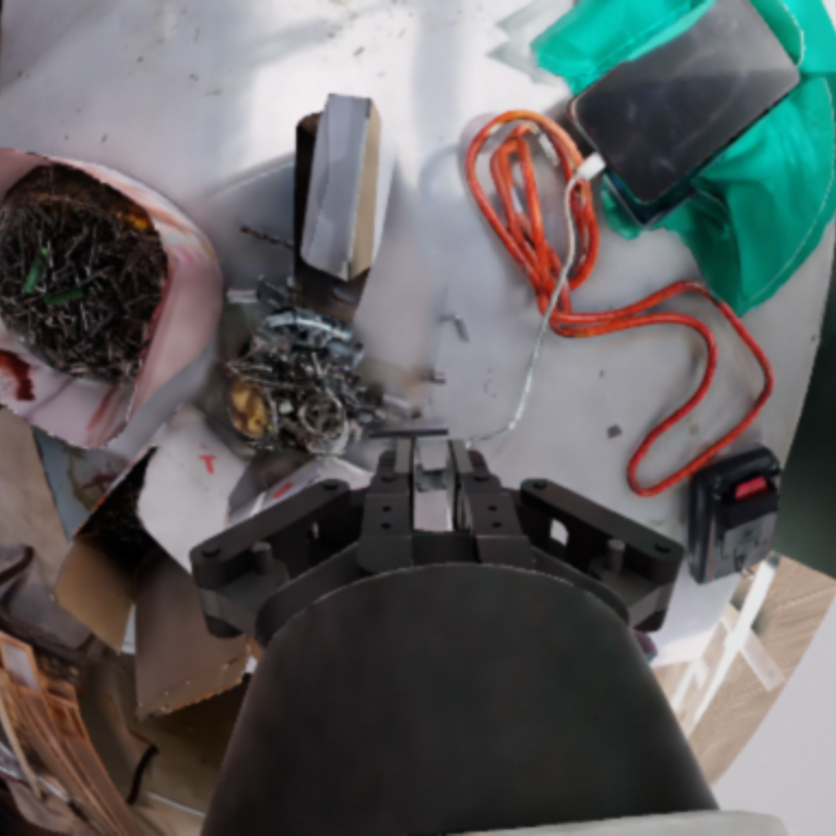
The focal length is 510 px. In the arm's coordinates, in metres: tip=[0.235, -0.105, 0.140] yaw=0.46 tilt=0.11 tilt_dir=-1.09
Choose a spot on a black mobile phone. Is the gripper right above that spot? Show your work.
Black mobile phone: at (704, 85)
Going straight down, the gripper lands at: (424, 370)
Offset right in the image: about 0.162 m
Offset up in the image: about 0.190 m
Image right, in the arm's axes = (cos(yaw), sin(yaw)) = (cos(0.46), sin(0.46)) = (0.896, 0.444)
Image up, in the arm's axes = (-sin(yaw), cos(yaw)) = (-0.444, 0.896)
Move = offset right * image right + offset up * image up = 0.162 * (0.896, 0.444) + 0.190 * (-0.444, 0.896) = (0.061, 0.242) m
Goal = tip + move = (0.235, -0.105) + (0.061, 0.242) = (0.296, 0.137) m
Distance to move = sqrt(0.061^2 + 0.242^2) = 0.250 m
Lined up (within 0.02 m)? 0.250 >= 0.02, so no
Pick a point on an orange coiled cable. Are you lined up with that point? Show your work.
Orange coiled cable: at (584, 216)
Going straight down, the gripper lands at: (424, 370)
Offset right in the image: about 0.094 m
Offset up in the image: about 0.099 m
Image right, in the arm's axes = (cos(yaw), sin(yaw)) = (cos(0.46), sin(0.46)) = (0.896, 0.444)
Image up, in the arm's axes = (-sin(yaw), cos(yaw)) = (-0.444, 0.896)
Move = offset right * image right + offset up * image up = 0.094 * (0.896, 0.444) + 0.099 * (-0.444, 0.896) = (0.040, 0.130) m
Goal = tip + move = (0.235, -0.105) + (0.040, 0.130) = (0.275, 0.025) m
Distance to move = sqrt(0.040^2 + 0.130^2) = 0.136 m
Lined up (within 0.02 m)? 0.136 >= 0.02, so no
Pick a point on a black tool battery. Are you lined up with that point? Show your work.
Black tool battery: at (739, 508)
Going straight down, the gripper lands at: (424, 370)
Offset right in the image: about 0.228 m
Offset up in the image: about -0.084 m
Image right, in the arm's axes = (cos(yaw), sin(yaw)) = (cos(0.46), sin(0.46)) = (0.896, 0.444)
Image up, in the arm's axes = (-sin(yaw), cos(yaw)) = (-0.444, 0.896)
Move = offset right * image right + offset up * image up = 0.228 * (0.896, 0.444) + (-0.084) * (-0.444, 0.896) = (0.242, 0.026) m
Goal = tip + move = (0.235, -0.105) + (0.242, 0.026) = (0.477, -0.079) m
Distance to move = sqrt(0.242^2 + 0.026^2) = 0.243 m
Lined up (within 0.02 m)? 0.243 >= 0.02, so no
